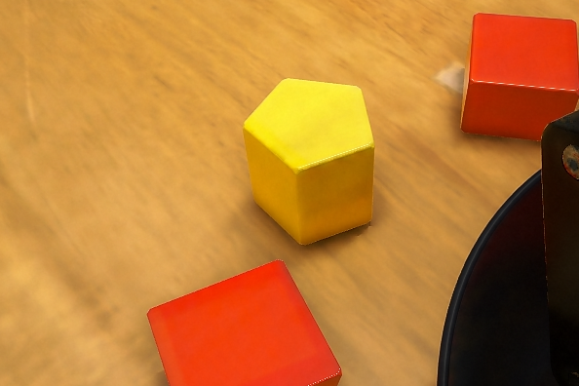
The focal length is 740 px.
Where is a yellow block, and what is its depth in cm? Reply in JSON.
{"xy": [311, 178], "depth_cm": 22.1}
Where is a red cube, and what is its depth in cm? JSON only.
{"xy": [536, 65], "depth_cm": 25.8}
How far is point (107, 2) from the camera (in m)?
0.331
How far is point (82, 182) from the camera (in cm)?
26.9
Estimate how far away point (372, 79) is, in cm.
29.5
